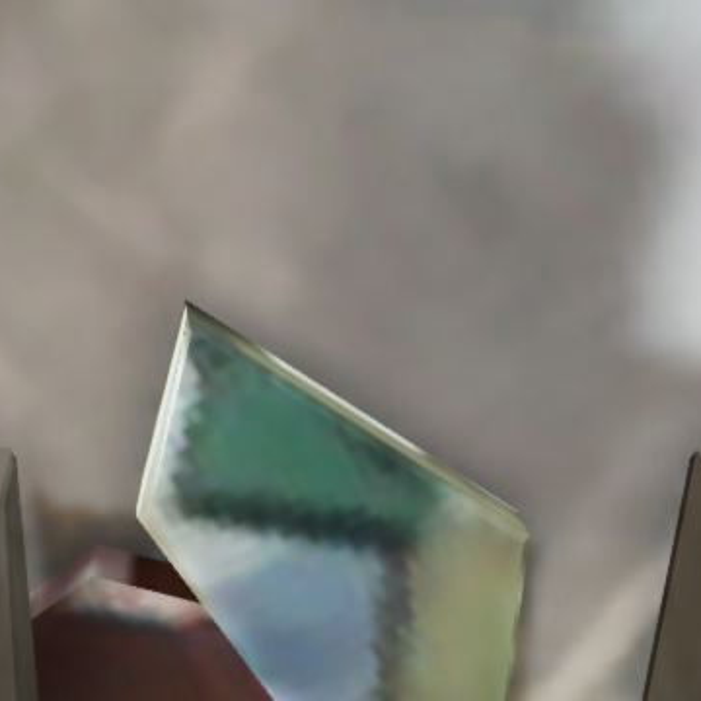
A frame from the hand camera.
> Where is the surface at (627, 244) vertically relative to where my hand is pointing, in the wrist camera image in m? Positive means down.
-0.02
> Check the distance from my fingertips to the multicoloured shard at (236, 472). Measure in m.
0.01
